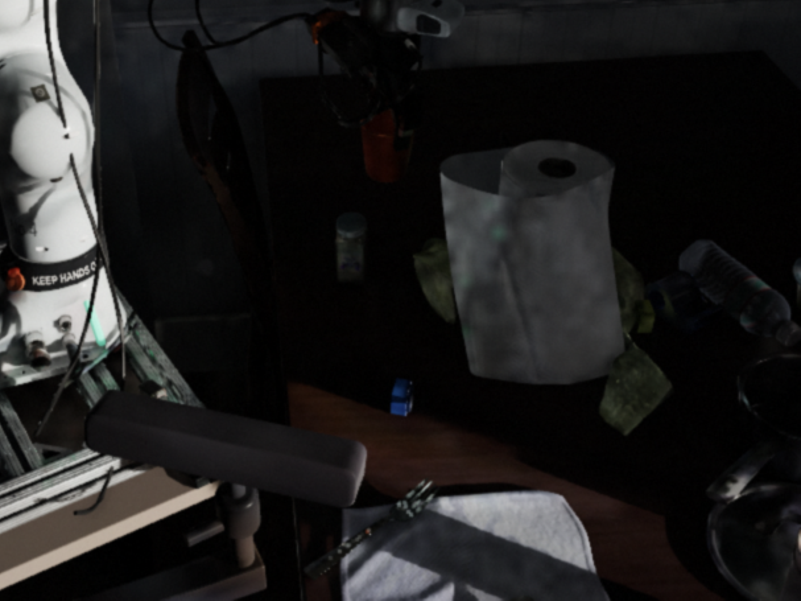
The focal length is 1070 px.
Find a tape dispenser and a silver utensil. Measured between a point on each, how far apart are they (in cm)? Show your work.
Tape dispenser: at (665, 299), depth ~ 145.7 cm
Silver utensil: at (397, 511), depth ~ 121.9 cm
Gap across the image ~ 45.6 cm
Depth gap = 145.7 - 121.9 = 23.8 cm
Total distance = sqrt(gap across the image**2 + depth gap**2) = sqrt(45.6**2 + 23.8**2) = 51.4 cm
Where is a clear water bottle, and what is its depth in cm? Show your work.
Location: (759, 312)
Opposite edges: (687, 247), (781, 327)
Apparent size = sqrt((781 - 687)**2 + (327 - 247)**2) = 123 px
Physical size ~ 17.2 cm
Depth = focal length * physical size / apparent size = 1070 * 17.2 / 123 = 149.6 cm
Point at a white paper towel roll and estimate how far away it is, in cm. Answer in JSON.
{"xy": [560, 200], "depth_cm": 118.8}
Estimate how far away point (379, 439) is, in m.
1.316
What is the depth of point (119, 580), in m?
1.704
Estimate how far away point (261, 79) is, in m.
2.060
